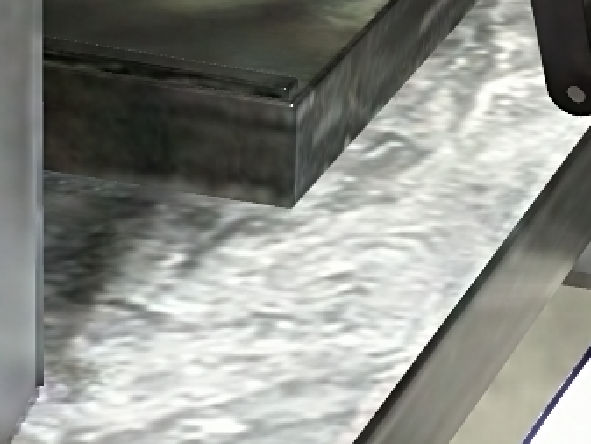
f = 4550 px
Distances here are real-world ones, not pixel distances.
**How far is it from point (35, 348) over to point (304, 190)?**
0.15 m.

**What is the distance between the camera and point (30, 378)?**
1.14 m.

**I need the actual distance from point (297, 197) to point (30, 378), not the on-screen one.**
0.15 m.

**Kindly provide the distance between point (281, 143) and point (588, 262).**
0.21 m.

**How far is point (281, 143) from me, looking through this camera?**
1.26 m.

